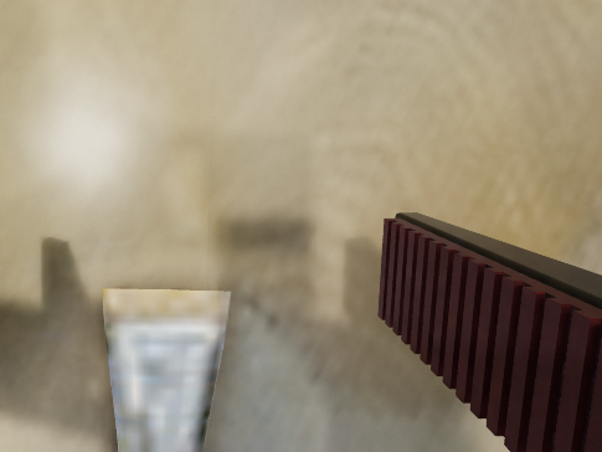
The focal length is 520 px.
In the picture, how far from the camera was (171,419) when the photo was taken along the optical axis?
150 mm

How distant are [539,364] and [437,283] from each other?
0.087 feet

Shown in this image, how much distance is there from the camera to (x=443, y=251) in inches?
3.49

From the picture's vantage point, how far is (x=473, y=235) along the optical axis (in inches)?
3.70

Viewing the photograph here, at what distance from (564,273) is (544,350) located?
0.037 feet

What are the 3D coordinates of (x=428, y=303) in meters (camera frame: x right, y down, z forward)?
(0.020, 0.013, 0.094)

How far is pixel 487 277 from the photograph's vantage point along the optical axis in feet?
0.253

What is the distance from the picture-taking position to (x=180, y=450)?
0.150 meters

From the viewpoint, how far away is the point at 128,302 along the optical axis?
0.147m

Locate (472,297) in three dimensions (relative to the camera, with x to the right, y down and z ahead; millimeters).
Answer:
(23, 10, 81)

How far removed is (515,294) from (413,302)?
2.9cm

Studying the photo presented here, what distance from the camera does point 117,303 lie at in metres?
0.146

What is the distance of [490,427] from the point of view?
0.077m

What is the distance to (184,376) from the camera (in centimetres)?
15.1

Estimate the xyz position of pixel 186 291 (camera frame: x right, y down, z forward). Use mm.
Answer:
(-36, 20, 154)
